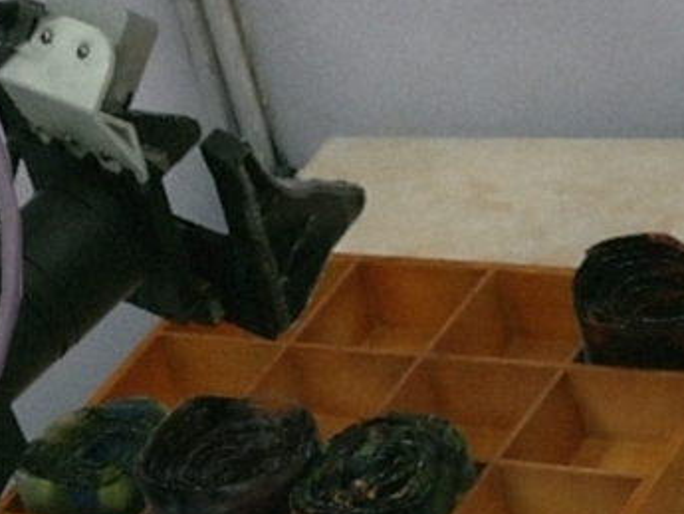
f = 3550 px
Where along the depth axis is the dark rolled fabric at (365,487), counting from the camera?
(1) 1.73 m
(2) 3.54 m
(1)
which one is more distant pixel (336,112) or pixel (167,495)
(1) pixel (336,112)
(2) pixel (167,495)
(1)
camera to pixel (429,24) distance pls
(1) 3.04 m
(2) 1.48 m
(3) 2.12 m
(3)
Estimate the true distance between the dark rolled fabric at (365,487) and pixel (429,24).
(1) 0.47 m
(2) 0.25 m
(1)
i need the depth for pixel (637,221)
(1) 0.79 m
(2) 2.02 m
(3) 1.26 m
(2)
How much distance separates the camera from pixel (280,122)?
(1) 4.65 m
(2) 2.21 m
(2)
